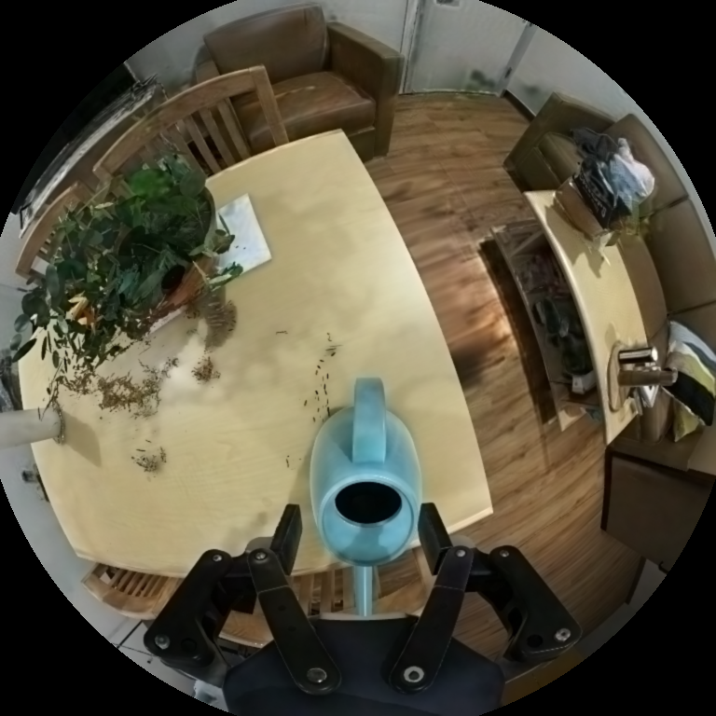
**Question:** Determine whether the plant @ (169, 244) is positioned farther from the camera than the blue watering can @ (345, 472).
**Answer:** yep

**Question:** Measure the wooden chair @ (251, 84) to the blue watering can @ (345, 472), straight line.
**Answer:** roughly 737 millimeters

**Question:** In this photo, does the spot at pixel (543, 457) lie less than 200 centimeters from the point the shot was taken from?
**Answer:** yep

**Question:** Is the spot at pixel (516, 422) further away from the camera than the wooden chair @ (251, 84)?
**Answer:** yep

